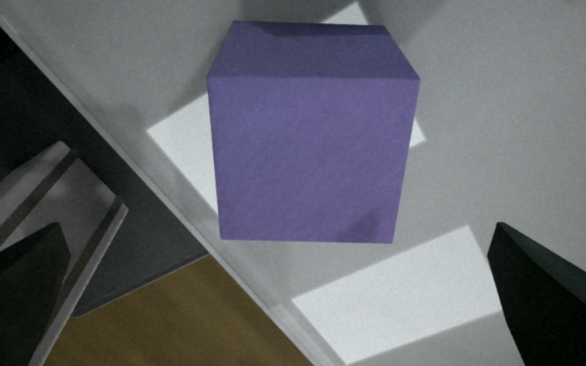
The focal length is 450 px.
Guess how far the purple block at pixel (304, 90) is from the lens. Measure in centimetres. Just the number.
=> 12.4
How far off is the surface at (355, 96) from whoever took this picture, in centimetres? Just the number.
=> 12.4
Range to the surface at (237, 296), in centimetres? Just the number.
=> 130.6
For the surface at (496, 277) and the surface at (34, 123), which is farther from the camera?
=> surface at (34, 123)
